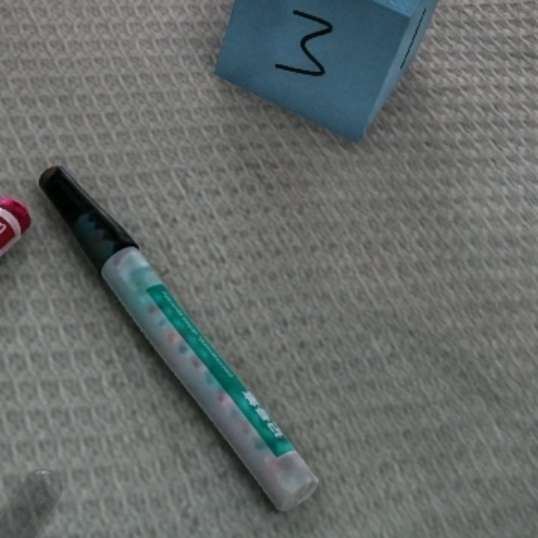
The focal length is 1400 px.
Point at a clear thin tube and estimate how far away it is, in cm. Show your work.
Location: (38, 489)
Opposite edges: (12, 498), (46, 520)
Apparent size = √((46 − 12)² + (520 − 498)²) = 40 px
Actual size ≈ 1.3 cm
Depth = focal length × actual size / apparent size = 1400 × 1.3 / 40 = 45.5 cm
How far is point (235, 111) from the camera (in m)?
0.595
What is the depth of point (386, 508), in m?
0.478
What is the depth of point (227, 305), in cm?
52.6
